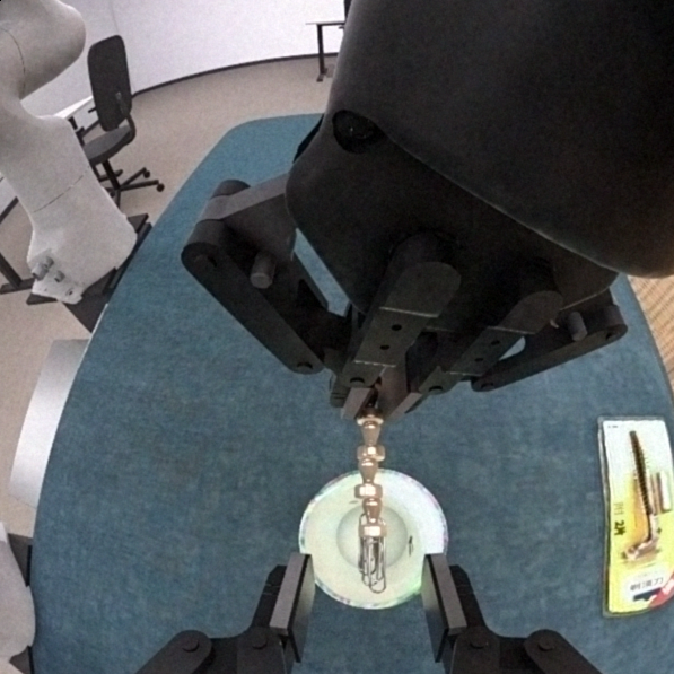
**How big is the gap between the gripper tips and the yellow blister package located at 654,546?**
28.9 centimeters

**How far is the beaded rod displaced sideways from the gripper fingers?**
Right 0.1 centimeters

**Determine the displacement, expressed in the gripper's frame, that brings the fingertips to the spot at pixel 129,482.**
Left 21.9 centimeters, down 6.2 centimeters, forward 13.4 centimeters

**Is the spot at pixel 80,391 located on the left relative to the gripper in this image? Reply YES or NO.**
YES

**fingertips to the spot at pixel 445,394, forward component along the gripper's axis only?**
19.6 centimeters

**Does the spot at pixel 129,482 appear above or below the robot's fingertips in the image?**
Above

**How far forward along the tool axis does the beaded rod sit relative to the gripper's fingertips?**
2.5 centimeters

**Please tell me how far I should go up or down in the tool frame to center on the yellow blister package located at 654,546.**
Down 10.9 centimeters

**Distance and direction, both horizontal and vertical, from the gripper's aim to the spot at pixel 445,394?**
Right 6.9 centimeters, up 1.3 centimeters

